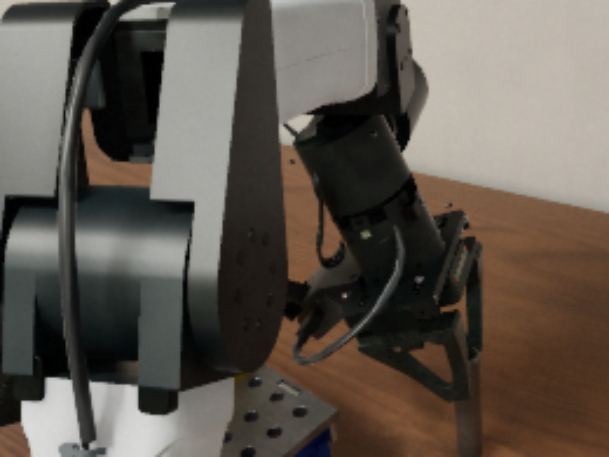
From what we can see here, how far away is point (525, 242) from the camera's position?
90.5 cm

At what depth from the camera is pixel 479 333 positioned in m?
0.650

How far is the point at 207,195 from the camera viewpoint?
295mm

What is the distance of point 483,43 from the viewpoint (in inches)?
36.57

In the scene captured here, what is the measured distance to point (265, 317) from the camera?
1.076 feet

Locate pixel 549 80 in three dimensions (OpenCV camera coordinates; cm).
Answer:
(23.6, -14.1, 90.8)

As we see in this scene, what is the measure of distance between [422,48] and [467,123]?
9.0 cm

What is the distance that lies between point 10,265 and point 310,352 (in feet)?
1.713

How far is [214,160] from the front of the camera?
0.296m

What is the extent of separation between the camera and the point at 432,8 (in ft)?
3.092

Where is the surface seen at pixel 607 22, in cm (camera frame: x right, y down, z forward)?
(27.1, -18.2, 84.4)

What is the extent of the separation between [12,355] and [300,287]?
0.340m

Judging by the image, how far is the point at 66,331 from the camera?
29.0cm

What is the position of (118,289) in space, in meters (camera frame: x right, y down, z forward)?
(-0.060, 0.020, 0.301)

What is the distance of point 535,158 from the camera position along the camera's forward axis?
96.3 centimetres
